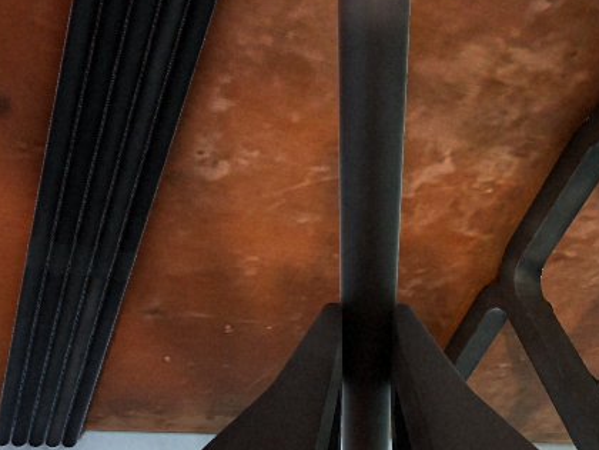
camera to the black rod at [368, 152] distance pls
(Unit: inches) 3.4 inches
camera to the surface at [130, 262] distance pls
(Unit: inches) 14.2 inches
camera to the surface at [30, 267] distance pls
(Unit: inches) 13.9 inches
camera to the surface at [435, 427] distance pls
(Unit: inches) 2.7 inches
